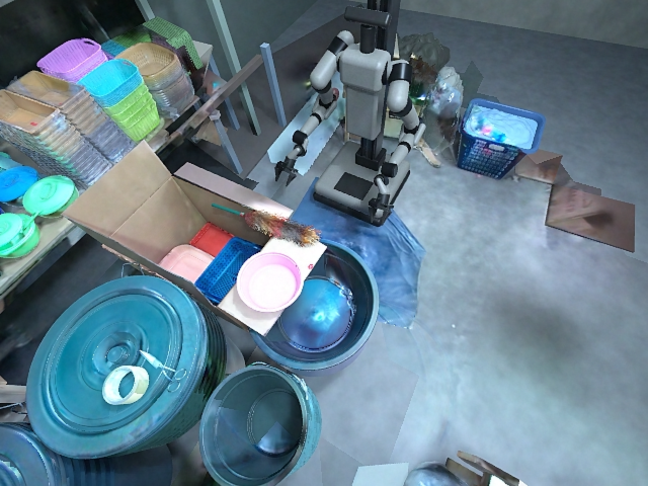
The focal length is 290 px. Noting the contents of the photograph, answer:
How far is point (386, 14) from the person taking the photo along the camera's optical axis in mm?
1033

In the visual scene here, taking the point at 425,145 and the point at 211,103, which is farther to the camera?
the point at 425,145

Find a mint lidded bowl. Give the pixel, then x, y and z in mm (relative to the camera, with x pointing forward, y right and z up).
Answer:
(45, 199), at (1188, -1133, 175)

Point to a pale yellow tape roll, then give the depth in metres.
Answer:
(110, 386), 0.795 metres

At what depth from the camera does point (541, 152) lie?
81.55 inches

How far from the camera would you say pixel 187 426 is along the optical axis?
3.090ft

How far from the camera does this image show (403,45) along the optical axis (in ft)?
6.370

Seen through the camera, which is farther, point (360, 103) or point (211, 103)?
point (211, 103)

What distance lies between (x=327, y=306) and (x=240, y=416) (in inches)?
21.86

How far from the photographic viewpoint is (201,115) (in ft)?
5.307

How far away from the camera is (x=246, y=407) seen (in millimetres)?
1163

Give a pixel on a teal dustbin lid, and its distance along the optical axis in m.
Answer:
(64, 407), 0.806 m

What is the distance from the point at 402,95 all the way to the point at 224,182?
0.926 meters

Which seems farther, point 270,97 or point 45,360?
point 270,97

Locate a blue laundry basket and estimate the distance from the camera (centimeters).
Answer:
(500, 135), 175.2 centimeters

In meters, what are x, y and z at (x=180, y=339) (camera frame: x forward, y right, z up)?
(0.884, -0.433, -0.292)

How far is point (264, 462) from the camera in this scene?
104.6 centimetres

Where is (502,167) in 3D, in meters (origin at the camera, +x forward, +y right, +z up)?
(1.870, 1.143, 0.483)

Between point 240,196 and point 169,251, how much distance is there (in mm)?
612

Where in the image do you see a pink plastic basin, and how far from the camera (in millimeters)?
(279, 278), 1173 millimeters

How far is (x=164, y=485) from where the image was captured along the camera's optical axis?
48.92 inches

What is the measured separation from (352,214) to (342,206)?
8.2 centimetres
